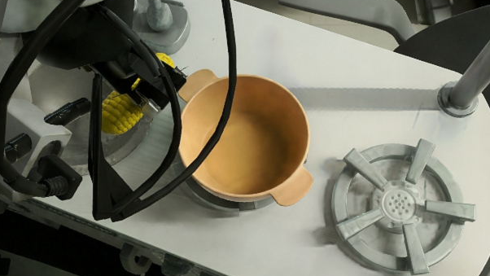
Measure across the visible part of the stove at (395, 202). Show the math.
Physical span: about 13.1 cm
Endpoints: (361, 151), (436, 263)
Apparent span = sqrt((436 - 361)^2 + (263 - 151)^2) = 135 px
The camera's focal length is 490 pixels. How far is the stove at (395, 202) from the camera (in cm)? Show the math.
Distance from the camera = focal length * physical span / apparent span = 490 * 13.1 / 135 = 47.5 cm
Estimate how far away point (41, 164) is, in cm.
23.0
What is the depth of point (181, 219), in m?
0.490
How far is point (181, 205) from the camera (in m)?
0.495
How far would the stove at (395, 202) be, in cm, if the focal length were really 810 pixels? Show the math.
Distance from the camera = focal length * physical span / apparent span = 810 * 13.1 / 135 = 78.6 cm
